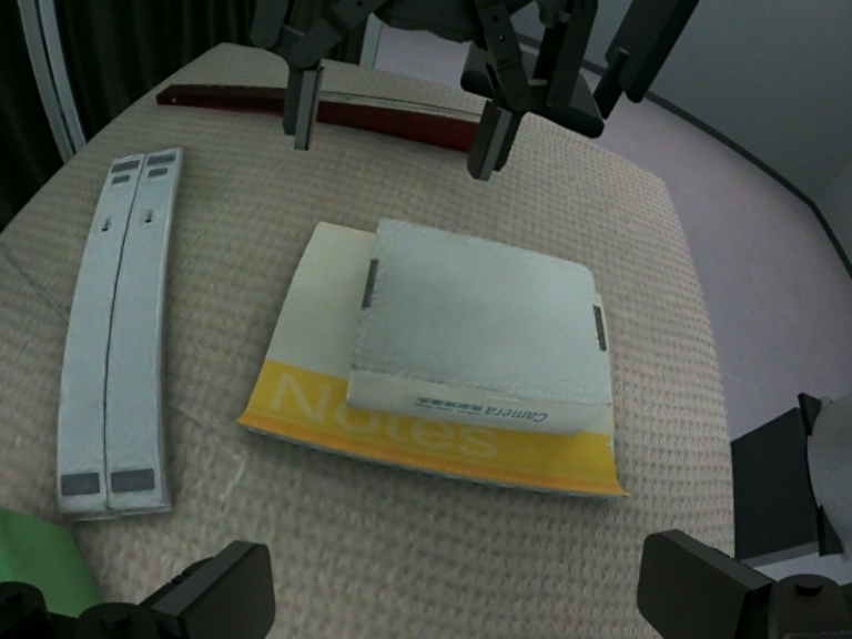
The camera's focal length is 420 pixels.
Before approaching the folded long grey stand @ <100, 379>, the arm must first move 17 centimetres left and 4 centimetres up.
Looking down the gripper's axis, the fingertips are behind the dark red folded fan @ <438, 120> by 22 centimetres.
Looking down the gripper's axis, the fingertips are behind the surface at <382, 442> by 11 centimetres.
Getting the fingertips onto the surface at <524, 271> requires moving 5 centimetres right, 10 centimetres up and 13 centimetres forward.
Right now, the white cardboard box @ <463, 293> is 14 centimetres from the gripper tips.
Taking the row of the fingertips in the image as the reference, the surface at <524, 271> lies above it.
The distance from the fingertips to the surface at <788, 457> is 42 centimetres.
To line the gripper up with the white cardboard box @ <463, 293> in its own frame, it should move 1 centimetre right and 9 centimetres up.
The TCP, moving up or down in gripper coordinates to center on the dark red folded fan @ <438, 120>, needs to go 26 centimetres up.
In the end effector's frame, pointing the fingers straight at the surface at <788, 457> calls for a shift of 35 centimetres right and 5 centimetres down.
